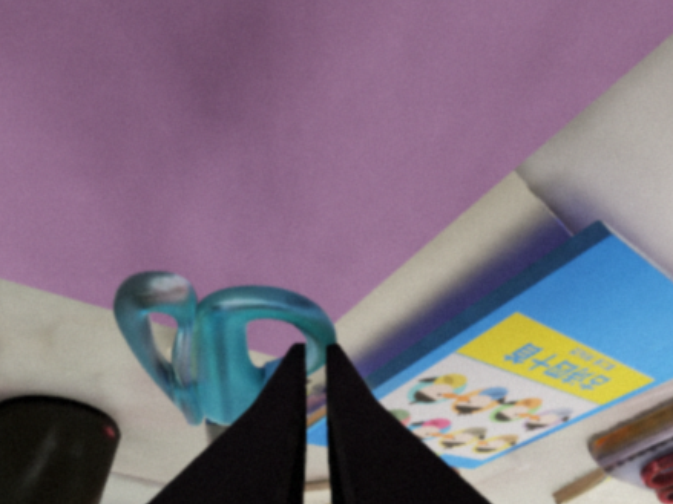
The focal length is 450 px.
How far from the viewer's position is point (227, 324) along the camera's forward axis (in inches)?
3.91

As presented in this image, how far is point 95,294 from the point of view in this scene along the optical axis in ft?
0.591

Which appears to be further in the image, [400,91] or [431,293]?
[431,293]

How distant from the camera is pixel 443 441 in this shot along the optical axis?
0.309 m

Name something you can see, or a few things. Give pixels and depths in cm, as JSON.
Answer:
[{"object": "blue picture cover book", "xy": [514, 350], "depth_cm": 22.5}, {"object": "blue handled scissors", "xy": [203, 376], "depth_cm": 11.3}]

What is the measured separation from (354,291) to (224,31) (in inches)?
4.70

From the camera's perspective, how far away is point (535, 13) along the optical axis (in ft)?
0.392

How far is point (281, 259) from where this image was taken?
178 millimetres

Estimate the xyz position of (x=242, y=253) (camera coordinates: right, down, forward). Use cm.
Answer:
(-3.6, 0.0, 17.3)

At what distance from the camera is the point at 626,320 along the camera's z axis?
0.717 ft

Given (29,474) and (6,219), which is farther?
(29,474)

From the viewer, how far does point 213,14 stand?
4.35 inches

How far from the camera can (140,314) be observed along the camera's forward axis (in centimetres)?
9.5

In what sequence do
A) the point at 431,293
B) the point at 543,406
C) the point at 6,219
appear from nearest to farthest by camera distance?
1. the point at 6,219
2. the point at 431,293
3. the point at 543,406

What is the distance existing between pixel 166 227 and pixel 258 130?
0.052 metres

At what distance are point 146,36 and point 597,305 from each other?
207 mm

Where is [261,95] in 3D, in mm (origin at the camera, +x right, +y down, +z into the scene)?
(-22, -46, 128)

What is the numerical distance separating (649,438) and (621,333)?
14.6 centimetres
